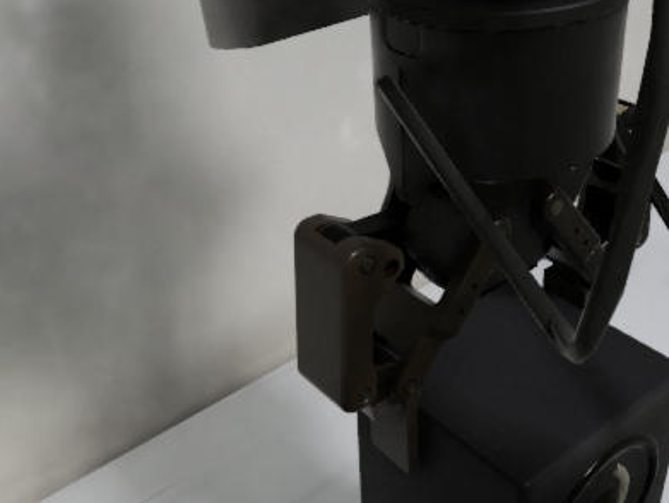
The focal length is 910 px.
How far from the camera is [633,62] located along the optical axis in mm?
880

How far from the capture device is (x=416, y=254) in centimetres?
28.1

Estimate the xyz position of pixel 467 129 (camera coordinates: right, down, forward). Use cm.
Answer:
(3.7, -3.4, 25.3)

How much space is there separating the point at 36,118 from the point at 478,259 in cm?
30.1

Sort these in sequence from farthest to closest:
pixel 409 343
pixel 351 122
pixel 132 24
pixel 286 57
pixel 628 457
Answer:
pixel 351 122
pixel 286 57
pixel 132 24
pixel 628 457
pixel 409 343

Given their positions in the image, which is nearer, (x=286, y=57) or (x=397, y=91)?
(x=397, y=91)

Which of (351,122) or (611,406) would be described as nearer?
(611,406)

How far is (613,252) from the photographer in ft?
0.482

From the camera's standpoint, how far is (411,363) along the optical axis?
0.963ft

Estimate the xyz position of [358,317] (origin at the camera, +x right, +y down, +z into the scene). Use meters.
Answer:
(0.007, 0.020, 0.269)

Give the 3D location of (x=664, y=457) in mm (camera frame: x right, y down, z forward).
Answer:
(124, 77, 337)

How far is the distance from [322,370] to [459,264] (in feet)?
0.180

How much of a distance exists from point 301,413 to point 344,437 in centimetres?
3.8

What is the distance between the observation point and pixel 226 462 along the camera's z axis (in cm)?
58.0

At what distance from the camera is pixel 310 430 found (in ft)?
1.968

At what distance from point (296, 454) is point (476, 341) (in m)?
0.274

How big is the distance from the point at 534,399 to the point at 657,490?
3.15 inches

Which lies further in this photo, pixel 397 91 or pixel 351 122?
pixel 351 122

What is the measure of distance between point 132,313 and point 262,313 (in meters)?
0.110

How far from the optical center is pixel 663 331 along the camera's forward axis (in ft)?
2.177

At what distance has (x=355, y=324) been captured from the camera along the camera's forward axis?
269 millimetres

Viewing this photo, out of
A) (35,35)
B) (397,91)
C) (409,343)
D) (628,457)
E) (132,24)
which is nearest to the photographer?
(397,91)

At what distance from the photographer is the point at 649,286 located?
712 mm
